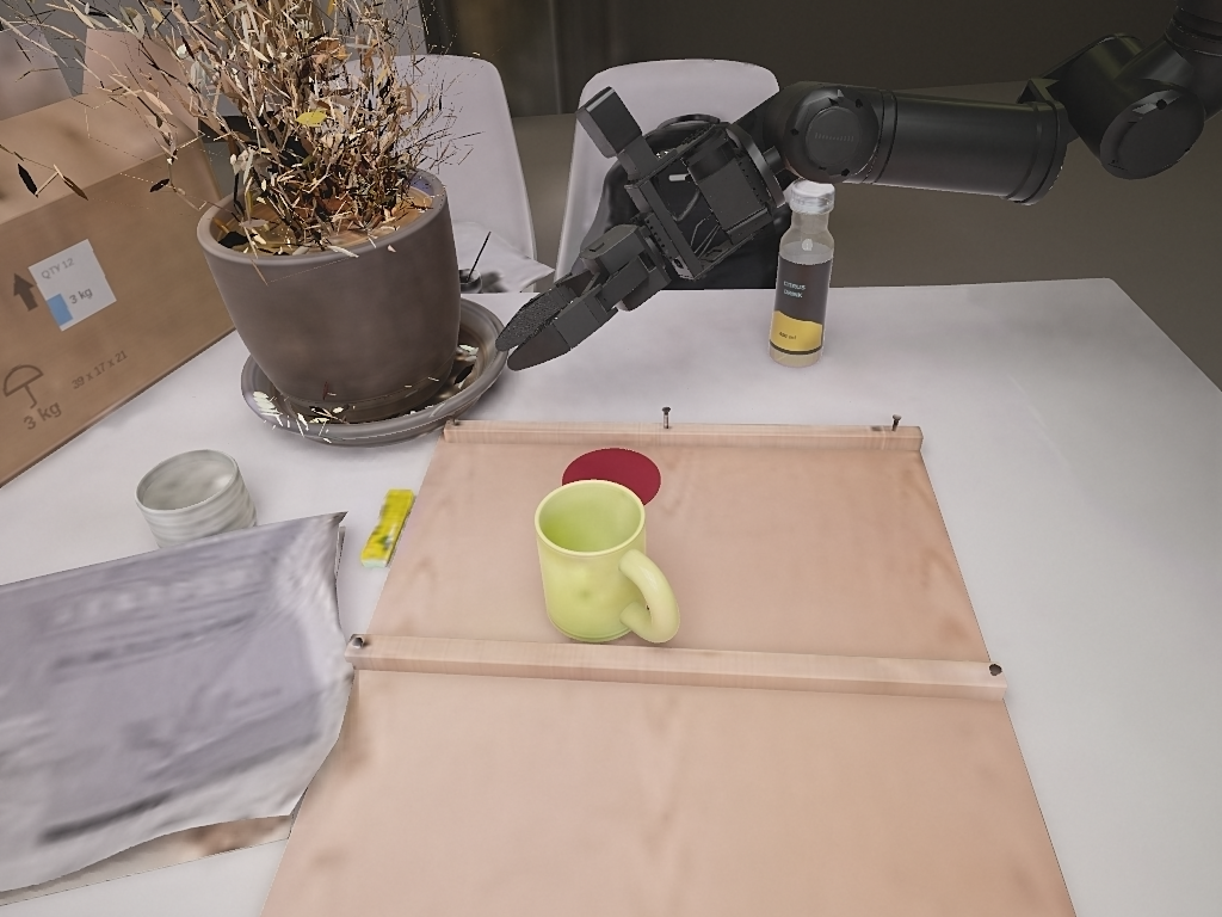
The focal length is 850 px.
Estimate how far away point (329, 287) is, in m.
0.73
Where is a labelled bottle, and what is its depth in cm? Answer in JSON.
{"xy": [806, 281], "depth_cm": 84.9}
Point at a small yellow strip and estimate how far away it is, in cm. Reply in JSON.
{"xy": [382, 533], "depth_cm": 72.7}
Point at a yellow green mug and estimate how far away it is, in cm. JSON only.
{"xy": [576, 555], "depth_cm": 57.0}
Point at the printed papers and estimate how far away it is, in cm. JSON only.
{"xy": [207, 738], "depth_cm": 57.8}
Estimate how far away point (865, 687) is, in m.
0.58
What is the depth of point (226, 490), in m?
0.71
